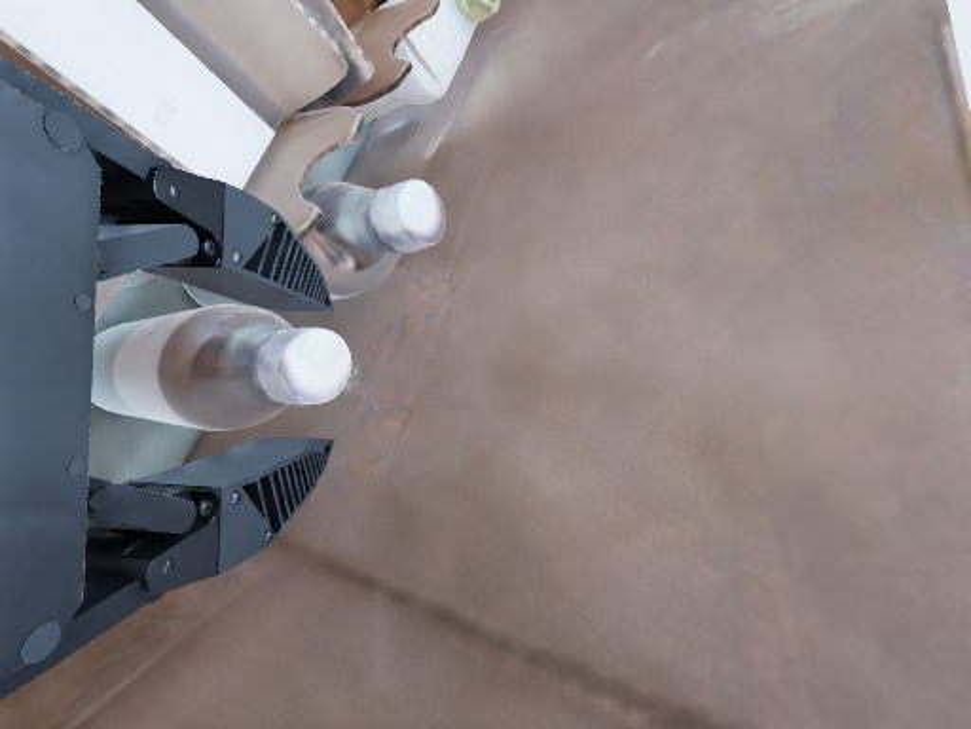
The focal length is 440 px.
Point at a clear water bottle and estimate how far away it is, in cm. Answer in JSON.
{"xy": [241, 384], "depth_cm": 17.7}
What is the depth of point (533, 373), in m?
0.191
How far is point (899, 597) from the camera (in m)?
0.100
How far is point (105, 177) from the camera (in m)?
0.091
